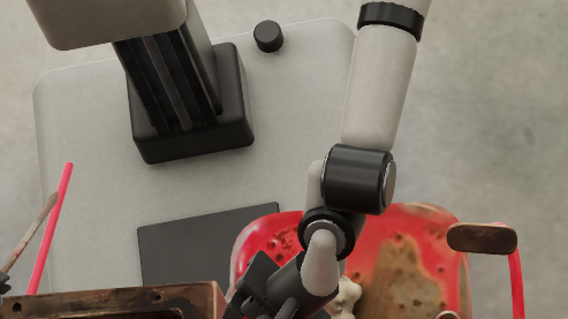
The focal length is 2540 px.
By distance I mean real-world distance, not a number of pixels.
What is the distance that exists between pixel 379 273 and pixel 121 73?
3.233ft

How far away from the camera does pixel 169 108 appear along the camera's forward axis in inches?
134.89

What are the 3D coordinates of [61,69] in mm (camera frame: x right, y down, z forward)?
(-320, -129, 3643)

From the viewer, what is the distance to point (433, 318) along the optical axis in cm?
268.6

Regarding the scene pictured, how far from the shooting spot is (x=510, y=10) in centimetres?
376.6

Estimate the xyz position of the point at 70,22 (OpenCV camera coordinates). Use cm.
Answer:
(-24.6, -15.8, 292.3)

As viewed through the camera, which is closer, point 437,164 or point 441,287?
point 441,287

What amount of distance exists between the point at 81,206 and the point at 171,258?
0.522 feet

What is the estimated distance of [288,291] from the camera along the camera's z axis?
2478 millimetres

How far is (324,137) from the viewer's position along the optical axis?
3.516 m

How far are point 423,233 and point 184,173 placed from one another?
0.851 metres

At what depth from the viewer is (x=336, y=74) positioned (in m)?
3.556

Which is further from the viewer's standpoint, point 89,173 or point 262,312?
point 89,173

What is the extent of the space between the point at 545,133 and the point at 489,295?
264mm

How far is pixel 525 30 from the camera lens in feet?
12.298

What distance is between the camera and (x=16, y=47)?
3878 mm

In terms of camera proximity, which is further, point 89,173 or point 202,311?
point 89,173
